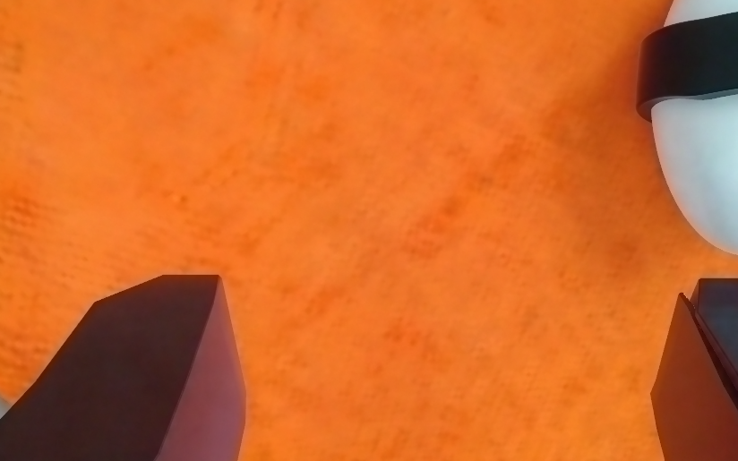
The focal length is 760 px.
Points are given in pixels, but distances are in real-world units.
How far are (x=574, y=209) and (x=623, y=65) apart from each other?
0.097 ft

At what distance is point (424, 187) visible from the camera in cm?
14.5

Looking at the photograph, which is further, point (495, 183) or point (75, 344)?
point (495, 183)

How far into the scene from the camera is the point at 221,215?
0.141 m

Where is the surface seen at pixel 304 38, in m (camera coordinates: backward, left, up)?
(-0.139, 0.011, 0.034)

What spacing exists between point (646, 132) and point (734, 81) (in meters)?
0.036

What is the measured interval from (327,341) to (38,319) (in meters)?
0.051

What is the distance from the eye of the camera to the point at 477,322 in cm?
15.1

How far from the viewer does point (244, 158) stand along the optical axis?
14.1 cm

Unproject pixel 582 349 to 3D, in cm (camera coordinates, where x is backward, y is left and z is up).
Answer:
(-15.4, -4.4, -2.5)

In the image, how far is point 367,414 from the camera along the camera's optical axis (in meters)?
0.150

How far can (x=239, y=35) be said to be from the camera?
13.8cm

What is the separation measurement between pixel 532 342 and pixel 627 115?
1.93 inches

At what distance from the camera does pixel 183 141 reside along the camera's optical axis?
5.47 inches

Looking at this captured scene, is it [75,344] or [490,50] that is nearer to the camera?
[75,344]

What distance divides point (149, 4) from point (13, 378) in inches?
2.74

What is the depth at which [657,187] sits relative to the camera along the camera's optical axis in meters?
0.152

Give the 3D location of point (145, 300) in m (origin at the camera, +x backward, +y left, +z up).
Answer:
(-0.083, 0.024, -0.008)

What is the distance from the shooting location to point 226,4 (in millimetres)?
137
